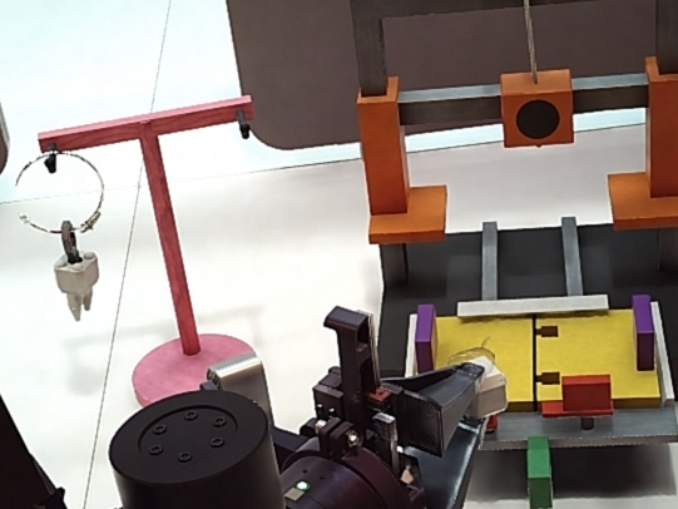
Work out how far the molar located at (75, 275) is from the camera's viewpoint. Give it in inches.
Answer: 35.9
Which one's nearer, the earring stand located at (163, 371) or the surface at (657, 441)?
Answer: surface at (657, 441)
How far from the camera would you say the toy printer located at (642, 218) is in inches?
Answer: 36.1
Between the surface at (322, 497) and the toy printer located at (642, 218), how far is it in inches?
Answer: 15.1
